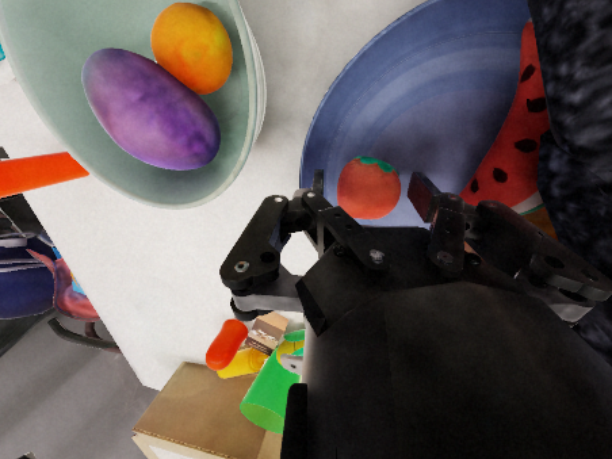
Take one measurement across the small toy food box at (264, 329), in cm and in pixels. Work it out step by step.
Physical size ≈ 4.3 cm
Opposite edges: (253, 324), (280, 338)
Size in pixels = √((280 − 253)² + (338 − 324)²) = 30 px
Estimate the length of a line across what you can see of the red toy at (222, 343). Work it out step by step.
Physical size ≈ 3.9 cm
Opposite edges: (214, 338), (237, 351)
Size in pixels = √((237 − 214)² + (351 − 338)²) = 26 px
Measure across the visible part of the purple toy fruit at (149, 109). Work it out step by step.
Physical size ≈ 5.8 cm
Opposite edges: (120, 147), (174, 77)
Size in pixels = √((174 − 120)² + (147 − 77)²) = 88 px
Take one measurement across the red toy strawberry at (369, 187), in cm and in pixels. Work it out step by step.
Physical size ≈ 4.6 cm
Opposite edges: (337, 187), (400, 187)
Size in pixels = 400 − 337 = 63 px
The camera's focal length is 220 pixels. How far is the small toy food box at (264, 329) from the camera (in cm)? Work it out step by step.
Depth = focal length × physical size ÷ size in pixels = 220 × 4.3 ÷ 30 = 31.5 cm
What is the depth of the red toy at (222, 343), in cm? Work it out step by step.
Depth = focal length × physical size ÷ size in pixels = 220 × 3.9 ÷ 26 = 33.0 cm
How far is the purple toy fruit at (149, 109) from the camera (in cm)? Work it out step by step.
Depth = focal length × physical size ÷ size in pixels = 220 × 5.8 ÷ 88 = 14.5 cm
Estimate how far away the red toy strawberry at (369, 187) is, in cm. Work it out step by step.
Depth = focal length × physical size ÷ size in pixels = 220 × 4.6 ÷ 63 = 16.1 cm
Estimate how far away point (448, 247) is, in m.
0.084
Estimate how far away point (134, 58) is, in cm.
13.2
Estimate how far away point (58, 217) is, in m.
0.342
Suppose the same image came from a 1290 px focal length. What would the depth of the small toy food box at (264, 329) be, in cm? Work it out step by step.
Depth = focal length × physical size ÷ size in pixels = 1290 × 4.3 ÷ 30 = 184.9 cm
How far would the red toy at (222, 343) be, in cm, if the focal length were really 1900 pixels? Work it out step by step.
Depth = focal length × physical size ÷ size in pixels = 1900 × 3.9 ÷ 26 = 285.0 cm
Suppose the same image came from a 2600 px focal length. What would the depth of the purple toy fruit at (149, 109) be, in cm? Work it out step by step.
Depth = focal length × physical size ÷ size in pixels = 2600 × 5.8 ÷ 88 = 171.4 cm
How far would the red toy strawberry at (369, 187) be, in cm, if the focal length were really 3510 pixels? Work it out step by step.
Depth = focal length × physical size ÷ size in pixels = 3510 × 4.6 ÷ 63 = 256.3 cm
